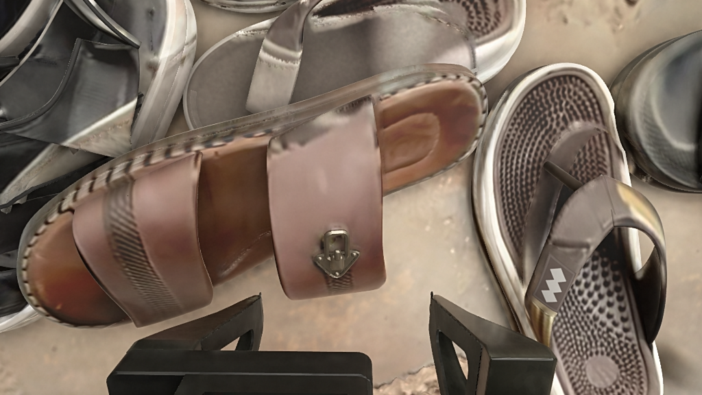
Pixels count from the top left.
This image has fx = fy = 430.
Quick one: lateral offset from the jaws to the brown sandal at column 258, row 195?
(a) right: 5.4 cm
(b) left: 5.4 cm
(b) left: 5.4 cm

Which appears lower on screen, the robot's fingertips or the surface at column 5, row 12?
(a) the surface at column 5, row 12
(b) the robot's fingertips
(b) the robot's fingertips

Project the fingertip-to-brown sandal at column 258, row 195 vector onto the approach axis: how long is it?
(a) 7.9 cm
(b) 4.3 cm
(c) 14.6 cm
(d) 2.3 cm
(a) 7.9 cm

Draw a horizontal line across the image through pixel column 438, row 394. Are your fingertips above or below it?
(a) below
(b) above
(b) above

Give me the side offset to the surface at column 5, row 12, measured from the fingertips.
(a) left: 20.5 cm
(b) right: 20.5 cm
(a) left: 20.5 cm

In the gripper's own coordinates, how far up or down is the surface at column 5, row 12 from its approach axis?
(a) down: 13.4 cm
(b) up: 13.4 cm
(b) up: 13.4 cm

